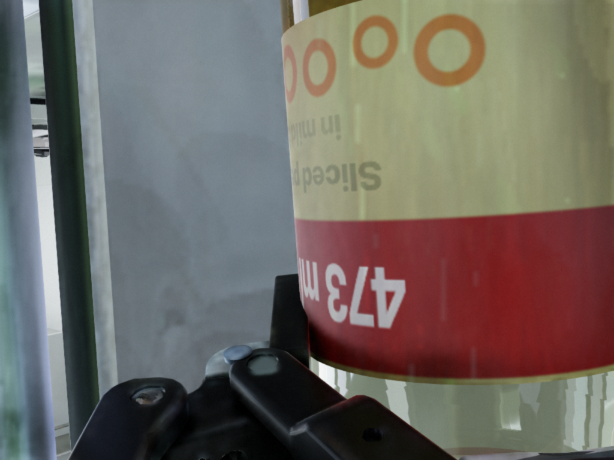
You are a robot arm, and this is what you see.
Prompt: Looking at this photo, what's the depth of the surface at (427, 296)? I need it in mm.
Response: 111

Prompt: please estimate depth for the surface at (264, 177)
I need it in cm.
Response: 28.1

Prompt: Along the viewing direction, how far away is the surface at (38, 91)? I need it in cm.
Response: 92.3

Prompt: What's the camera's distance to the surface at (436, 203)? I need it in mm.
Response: 109

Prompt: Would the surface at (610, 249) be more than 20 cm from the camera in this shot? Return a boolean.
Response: False

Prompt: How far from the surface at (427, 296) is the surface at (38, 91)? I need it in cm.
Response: 91.8

